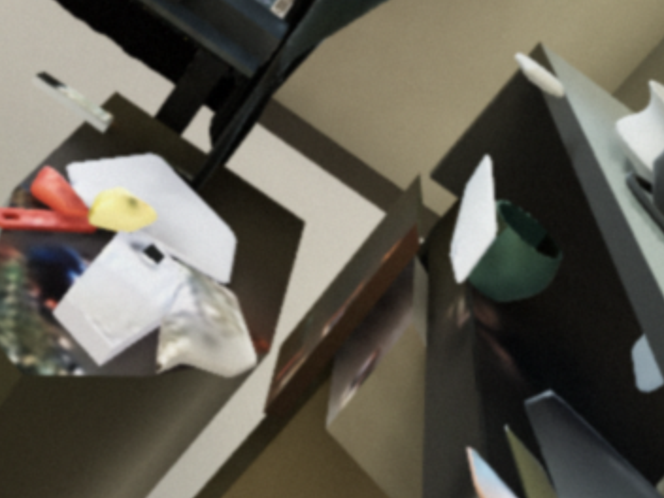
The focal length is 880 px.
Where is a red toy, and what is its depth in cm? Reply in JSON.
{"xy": [53, 185], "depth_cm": 98.4}
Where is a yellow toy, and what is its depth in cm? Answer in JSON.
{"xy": [106, 204], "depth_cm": 97.5}
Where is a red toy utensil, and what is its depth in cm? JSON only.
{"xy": [61, 221], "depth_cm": 97.8}
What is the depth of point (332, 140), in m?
2.870
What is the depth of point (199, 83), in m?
1.323
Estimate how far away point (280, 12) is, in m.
1.148
